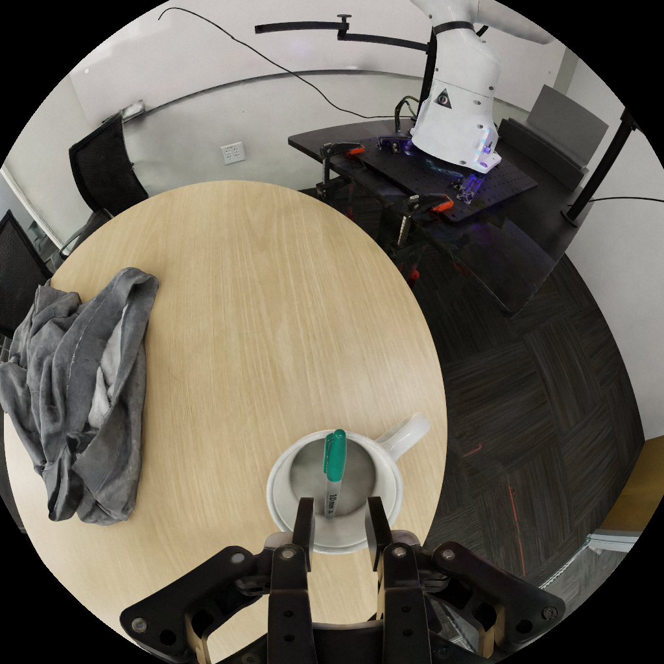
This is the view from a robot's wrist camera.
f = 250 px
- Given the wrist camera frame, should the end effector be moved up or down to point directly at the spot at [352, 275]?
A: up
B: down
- A
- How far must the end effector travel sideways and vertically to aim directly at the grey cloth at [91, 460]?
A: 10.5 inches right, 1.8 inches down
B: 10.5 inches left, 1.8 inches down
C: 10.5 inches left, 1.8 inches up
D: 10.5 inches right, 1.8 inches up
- B
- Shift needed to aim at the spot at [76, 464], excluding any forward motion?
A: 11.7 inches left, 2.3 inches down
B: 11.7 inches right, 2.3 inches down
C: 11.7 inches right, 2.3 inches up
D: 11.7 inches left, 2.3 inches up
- A
